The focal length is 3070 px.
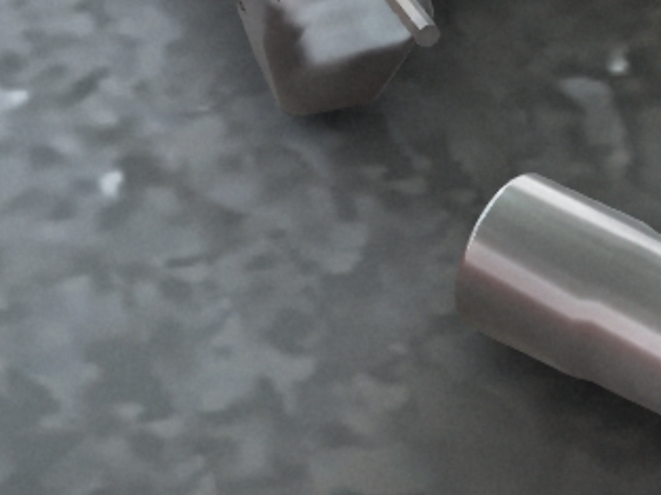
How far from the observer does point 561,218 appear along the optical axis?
0.410 metres

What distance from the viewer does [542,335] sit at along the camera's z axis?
40.9 cm

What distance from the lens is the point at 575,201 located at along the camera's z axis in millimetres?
414

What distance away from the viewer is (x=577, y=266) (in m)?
0.406

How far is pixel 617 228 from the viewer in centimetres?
40.9

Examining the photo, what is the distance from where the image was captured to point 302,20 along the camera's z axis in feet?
1.429

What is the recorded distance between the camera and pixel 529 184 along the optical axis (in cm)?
41.5

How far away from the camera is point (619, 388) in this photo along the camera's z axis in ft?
1.340

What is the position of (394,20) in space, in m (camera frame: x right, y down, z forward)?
(0.009, -0.033, 0.440)

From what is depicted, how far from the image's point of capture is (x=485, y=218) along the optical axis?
0.412 meters

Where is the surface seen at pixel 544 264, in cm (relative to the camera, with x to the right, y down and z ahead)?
(2.8, 0.2, 40.7)
